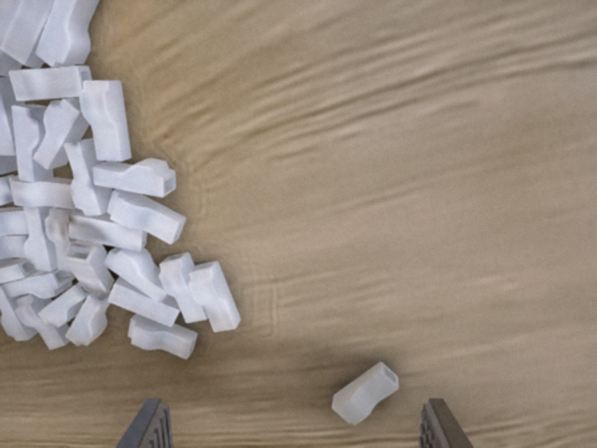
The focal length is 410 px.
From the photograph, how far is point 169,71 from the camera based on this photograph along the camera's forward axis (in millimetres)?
137

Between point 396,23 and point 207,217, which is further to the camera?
point 207,217

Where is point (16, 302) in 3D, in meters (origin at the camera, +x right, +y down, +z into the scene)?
(-0.122, 0.034, 0.177)

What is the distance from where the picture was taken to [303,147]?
0.448 feet

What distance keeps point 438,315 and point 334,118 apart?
0.08 metres

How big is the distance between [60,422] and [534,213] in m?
0.24

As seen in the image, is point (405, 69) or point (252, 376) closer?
point (405, 69)

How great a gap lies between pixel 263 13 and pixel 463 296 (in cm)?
11.3

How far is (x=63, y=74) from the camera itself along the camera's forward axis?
137mm

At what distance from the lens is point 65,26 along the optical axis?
0.13m

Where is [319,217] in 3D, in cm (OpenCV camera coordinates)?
(0.7, -0.2, 14.4)

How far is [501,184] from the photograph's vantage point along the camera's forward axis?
0.419 feet

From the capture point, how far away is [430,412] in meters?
0.13

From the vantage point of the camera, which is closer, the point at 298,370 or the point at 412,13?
the point at 412,13

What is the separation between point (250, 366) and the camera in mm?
173

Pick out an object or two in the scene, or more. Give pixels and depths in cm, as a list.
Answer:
- loose white connector (72,78): 13.7 cm

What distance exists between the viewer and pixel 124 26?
0.443 ft

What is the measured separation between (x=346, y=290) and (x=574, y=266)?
74 millimetres
